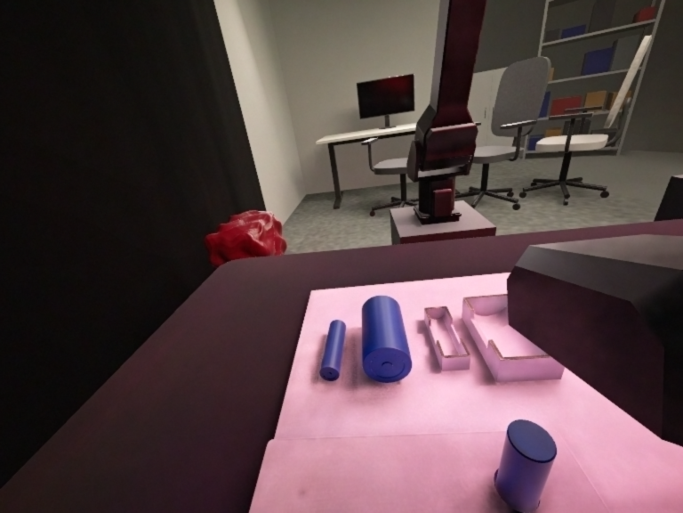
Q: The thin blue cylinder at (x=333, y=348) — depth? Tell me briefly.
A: Roughly 20.7 cm.
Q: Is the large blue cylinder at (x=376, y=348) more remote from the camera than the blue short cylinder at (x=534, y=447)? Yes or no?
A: yes
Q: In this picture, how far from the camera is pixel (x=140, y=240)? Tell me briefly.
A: About 107.6 cm.
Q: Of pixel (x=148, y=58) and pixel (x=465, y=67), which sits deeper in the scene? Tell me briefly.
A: The more distant is pixel (x=148, y=58).
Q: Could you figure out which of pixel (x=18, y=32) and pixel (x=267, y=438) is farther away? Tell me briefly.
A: pixel (x=18, y=32)
